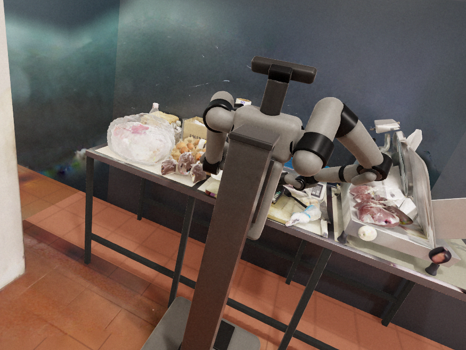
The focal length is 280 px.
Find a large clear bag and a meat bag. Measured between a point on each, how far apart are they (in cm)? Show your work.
Large clear bag: pixel (133, 146), depth ≈ 138.1 cm
Meat bag: pixel (372, 211), depth ≈ 106.5 cm
Difference in the image plane ≈ 103.0 cm
Depth difference = 138.1 − 106.5 = 31.6 cm
Distance = √(difference in the image plane² + depth difference²) = √(103.0² + 31.6²) = 107.7 cm
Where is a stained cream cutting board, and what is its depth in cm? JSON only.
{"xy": [274, 213], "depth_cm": 118.9}
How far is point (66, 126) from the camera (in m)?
2.377
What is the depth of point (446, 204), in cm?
95.8
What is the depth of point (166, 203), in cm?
221.0
